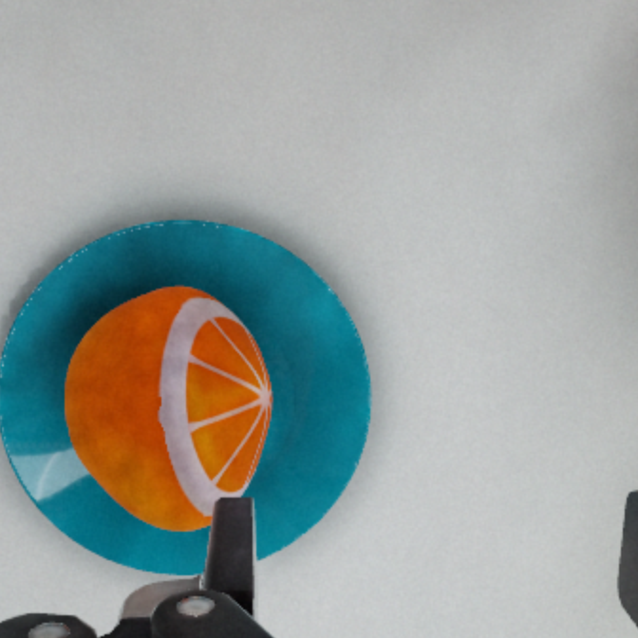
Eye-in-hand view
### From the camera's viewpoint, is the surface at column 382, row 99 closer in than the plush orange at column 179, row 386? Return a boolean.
false

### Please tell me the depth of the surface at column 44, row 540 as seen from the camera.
approx. 257 mm

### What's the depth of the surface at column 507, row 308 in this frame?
approx. 259 mm

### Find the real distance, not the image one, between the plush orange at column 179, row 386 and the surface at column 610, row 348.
approx. 128 mm

